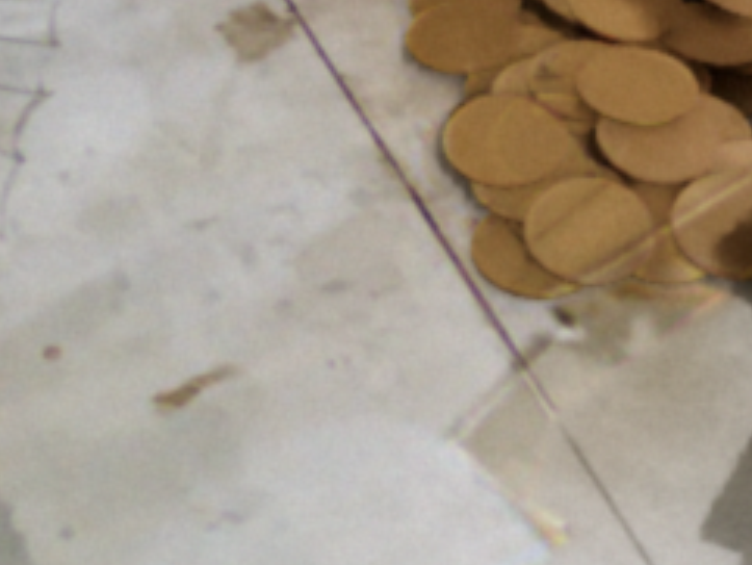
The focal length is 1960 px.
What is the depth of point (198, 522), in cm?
73.3
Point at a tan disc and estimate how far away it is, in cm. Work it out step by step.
Pixel: (469, 26)
Endpoints: (406, 37), (520, 37)
Apparent size = 520 - 406 = 114 px
Real size ≈ 5.5 cm
Distance = focal length * real size / apparent size = 1960 * 5.5 / 114 = 94.6 cm
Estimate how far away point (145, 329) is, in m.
0.806
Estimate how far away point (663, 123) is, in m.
0.893
